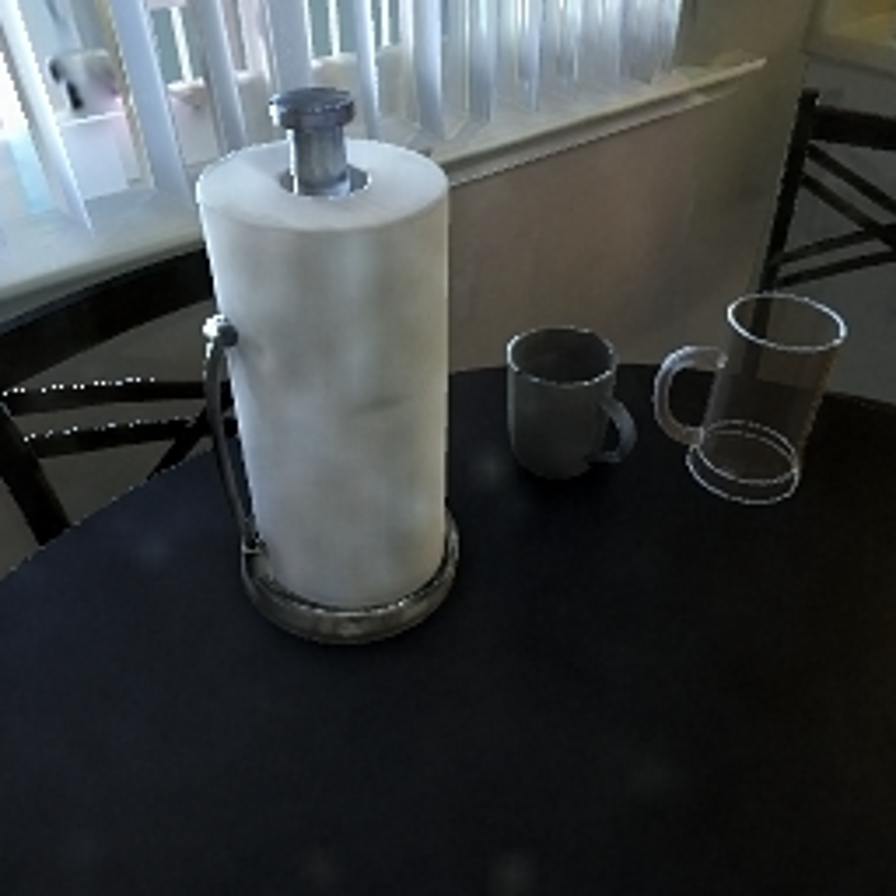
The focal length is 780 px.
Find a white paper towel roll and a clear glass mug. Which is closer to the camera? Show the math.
White paper towel roll: at (330, 407), depth ≈ 43.4 cm
Clear glass mug: at (757, 446), depth ≈ 62.6 cm
Depths: 43.4 < 62.6
Answer: white paper towel roll
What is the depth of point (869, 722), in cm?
50.5
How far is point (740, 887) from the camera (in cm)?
42.5
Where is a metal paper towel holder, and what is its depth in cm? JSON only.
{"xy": [372, 617], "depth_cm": 53.0}
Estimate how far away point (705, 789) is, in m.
0.466
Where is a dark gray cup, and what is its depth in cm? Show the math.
Position in the image: (540, 390)
Edges: (546, 325), (581, 472)
Size in the image = sqrt((581 - 546)^2 + (472 - 325)^2) = 151 px
True size ≈ 12.7 cm
Depth = focal length * true size / size in the image = 780 * 12.7 / 151 = 65.6 cm
